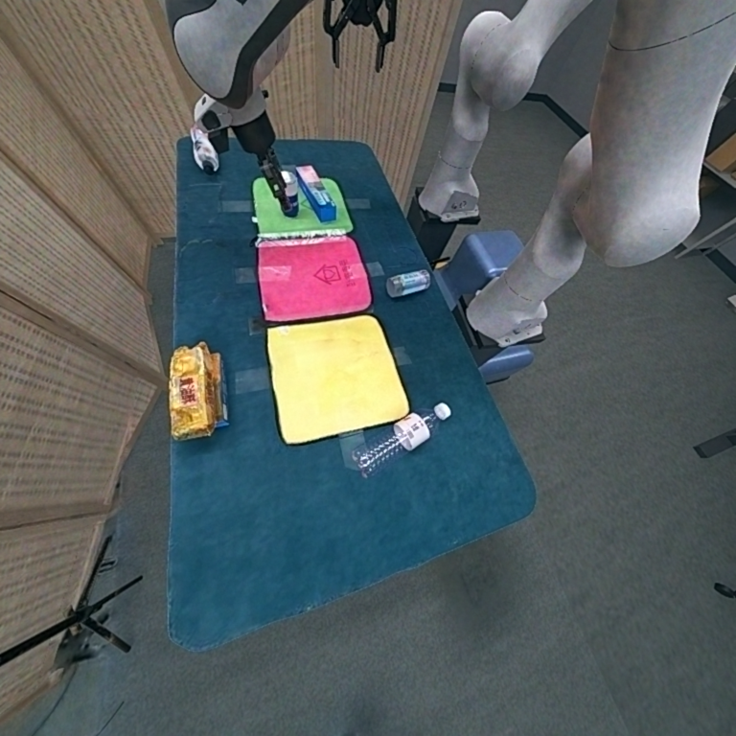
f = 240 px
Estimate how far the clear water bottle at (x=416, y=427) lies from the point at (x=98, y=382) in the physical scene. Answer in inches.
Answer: 43 inches
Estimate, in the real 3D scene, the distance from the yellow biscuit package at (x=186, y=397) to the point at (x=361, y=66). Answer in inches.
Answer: 60 inches
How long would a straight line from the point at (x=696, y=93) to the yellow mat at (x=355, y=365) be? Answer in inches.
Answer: 22 inches
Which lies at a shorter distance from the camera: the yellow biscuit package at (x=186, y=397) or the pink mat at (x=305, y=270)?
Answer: The yellow biscuit package
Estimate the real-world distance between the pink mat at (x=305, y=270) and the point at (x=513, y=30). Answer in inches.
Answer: 26 inches
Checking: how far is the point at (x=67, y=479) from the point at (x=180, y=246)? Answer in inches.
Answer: 34 inches
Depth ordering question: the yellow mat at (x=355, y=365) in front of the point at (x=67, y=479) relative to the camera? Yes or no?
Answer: Yes
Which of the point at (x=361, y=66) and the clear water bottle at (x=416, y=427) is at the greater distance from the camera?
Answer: The point at (x=361, y=66)
